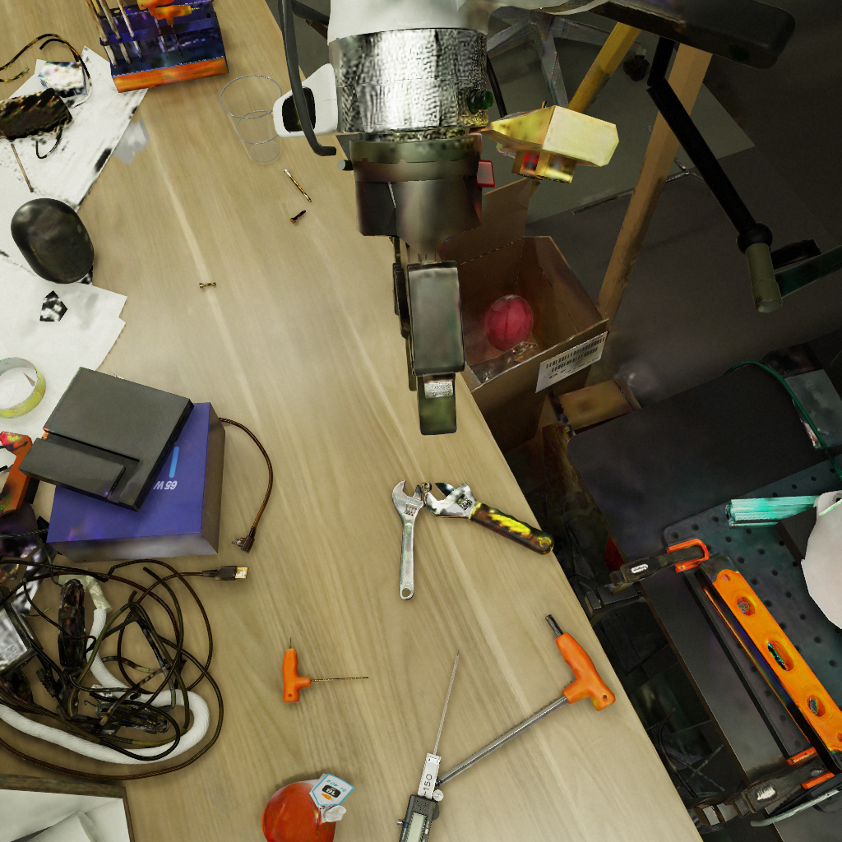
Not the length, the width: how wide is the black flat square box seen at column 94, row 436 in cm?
15.6cm

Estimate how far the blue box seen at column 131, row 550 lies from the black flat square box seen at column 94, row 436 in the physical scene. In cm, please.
14.3cm

